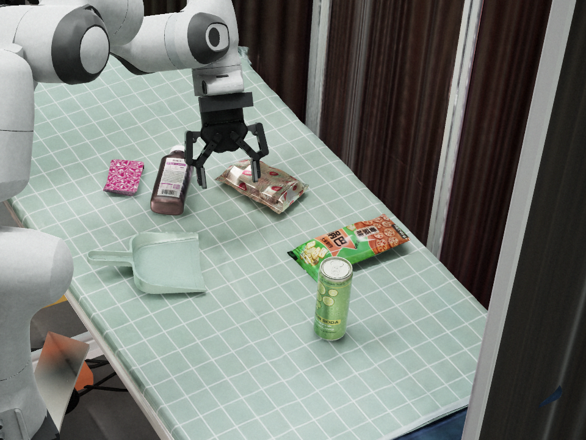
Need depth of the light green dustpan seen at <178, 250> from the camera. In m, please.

2.57 meters

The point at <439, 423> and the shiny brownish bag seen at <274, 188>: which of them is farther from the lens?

The shiny brownish bag seen at <274, 188>

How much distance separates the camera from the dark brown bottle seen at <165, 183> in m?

2.65 meters

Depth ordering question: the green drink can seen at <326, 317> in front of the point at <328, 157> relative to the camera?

Yes

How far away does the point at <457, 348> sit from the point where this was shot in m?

2.43 meters

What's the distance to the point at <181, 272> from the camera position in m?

2.53 meters

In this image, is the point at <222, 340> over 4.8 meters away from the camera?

No

